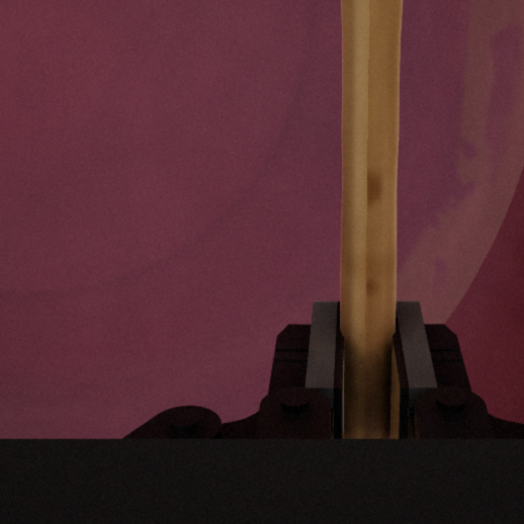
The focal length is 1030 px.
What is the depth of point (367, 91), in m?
0.18
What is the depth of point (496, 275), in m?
0.35
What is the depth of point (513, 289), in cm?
33.5
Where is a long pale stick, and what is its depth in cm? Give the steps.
Location: (378, 67)
Edges: (342, 126), (398, 127)
Apparent size = sqrt((398 - 342)**2 + (127 - 126)**2) = 56 px
Physical size ~ 1.0 cm
Distance = focal length * physical size / apparent size = 1030 * 1.0 / 56 = 18.4 cm
